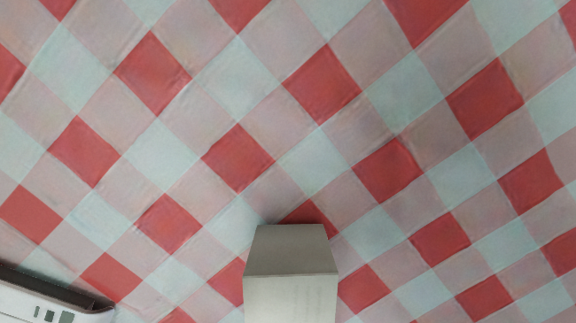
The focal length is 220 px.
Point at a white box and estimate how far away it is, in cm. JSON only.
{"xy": [273, 290], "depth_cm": 12.4}
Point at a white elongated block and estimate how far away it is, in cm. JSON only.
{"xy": [1, 294], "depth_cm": 17.6}
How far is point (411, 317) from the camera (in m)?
0.207
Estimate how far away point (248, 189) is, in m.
0.170
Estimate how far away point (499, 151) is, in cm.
16.2
